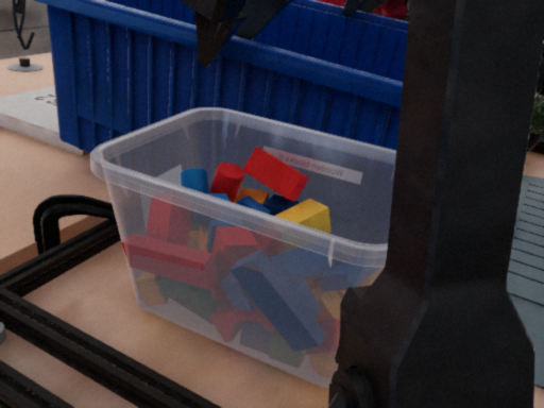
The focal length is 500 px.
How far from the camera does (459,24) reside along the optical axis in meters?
0.17

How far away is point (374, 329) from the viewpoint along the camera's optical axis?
213mm

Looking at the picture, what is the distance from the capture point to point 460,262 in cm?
19.7

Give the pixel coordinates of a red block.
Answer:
(264, 170)

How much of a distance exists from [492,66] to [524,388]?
0.437 feet

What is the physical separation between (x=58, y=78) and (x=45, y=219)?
0.22 meters

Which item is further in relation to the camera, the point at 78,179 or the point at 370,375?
the point at 78,179

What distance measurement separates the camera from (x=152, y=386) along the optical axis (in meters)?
0.37

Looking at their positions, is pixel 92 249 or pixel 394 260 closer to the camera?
pixel 394 260

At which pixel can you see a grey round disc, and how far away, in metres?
(24, 68), 1.157 metres

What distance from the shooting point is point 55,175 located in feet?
2.29

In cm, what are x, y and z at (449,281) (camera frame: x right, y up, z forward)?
(7.0, -3.0, 19.7)

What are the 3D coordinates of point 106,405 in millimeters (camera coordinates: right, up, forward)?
(-120, -146, 365)

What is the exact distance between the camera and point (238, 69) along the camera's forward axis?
1.722 feet

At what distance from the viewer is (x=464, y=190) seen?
0.620 ft

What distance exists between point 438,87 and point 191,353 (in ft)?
1.03

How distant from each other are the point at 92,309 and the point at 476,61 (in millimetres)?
391

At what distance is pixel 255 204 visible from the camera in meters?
0.47

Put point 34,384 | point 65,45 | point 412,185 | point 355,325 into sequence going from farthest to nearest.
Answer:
point 65,45
point 34,384
point 355,325
point 412,185
